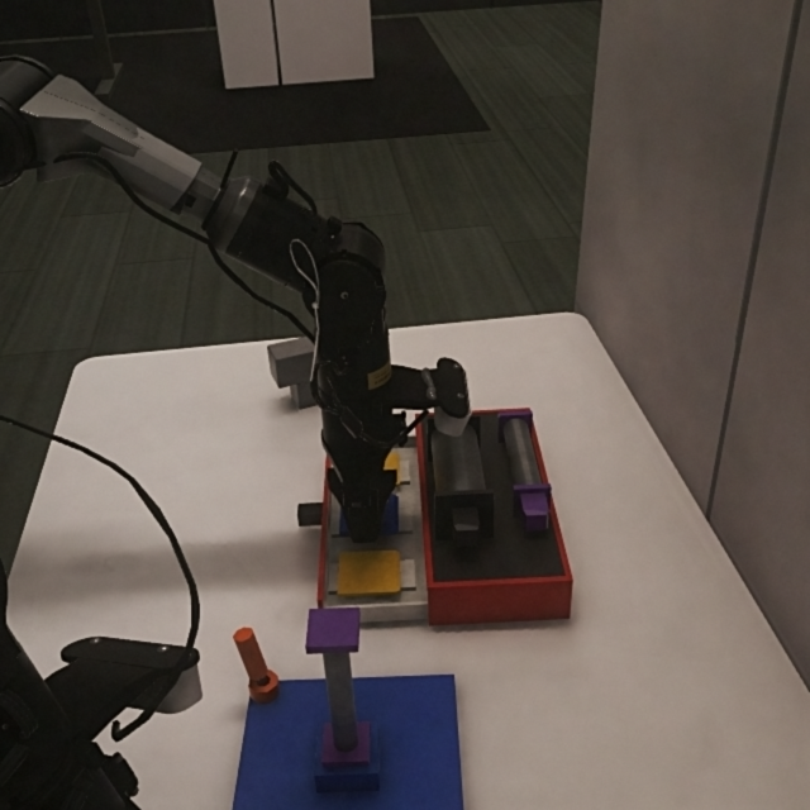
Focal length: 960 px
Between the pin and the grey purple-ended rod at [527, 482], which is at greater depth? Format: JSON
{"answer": "grey purple-ended rod"}
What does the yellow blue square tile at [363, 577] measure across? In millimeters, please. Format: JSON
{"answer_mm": 50}
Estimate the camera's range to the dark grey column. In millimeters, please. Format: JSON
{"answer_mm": 759}
